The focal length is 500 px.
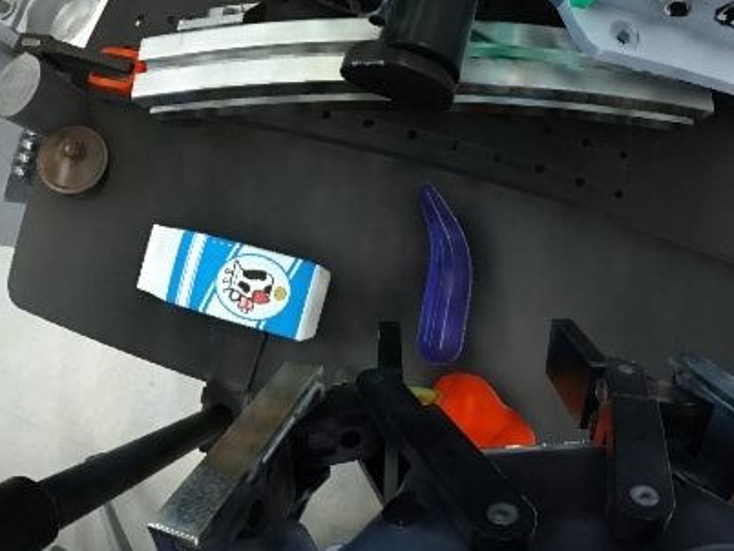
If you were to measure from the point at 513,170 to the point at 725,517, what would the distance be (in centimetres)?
22.8

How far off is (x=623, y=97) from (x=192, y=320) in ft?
0.909

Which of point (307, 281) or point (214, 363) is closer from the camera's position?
point (307, 281)

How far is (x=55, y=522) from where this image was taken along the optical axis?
10.6cm

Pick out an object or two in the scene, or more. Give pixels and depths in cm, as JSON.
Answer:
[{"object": "milk carton", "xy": [190, 274], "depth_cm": 24.4}, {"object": "purple eggplant", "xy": [450, 329], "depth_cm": 25.0}, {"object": "black cylinder", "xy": [411, 19], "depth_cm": 19.2}]

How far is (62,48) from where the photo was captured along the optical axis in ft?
0.850

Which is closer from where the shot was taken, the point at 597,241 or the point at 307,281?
the point at 307,281

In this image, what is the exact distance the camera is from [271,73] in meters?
0.239

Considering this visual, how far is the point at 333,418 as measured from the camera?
116 millimetres

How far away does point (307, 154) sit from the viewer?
0.289 meters

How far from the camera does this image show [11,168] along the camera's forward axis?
506 mm

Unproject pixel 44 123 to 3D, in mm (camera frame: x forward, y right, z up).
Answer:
(263, -207, 99)

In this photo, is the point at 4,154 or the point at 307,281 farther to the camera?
the point at 4,154

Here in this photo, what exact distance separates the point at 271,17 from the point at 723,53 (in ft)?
0.879

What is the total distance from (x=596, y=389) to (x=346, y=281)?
6.86 inches

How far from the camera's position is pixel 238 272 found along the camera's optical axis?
242 mm

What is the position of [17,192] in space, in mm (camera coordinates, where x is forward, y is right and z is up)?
(526, -452, 110)

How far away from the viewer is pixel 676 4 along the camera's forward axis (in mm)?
167
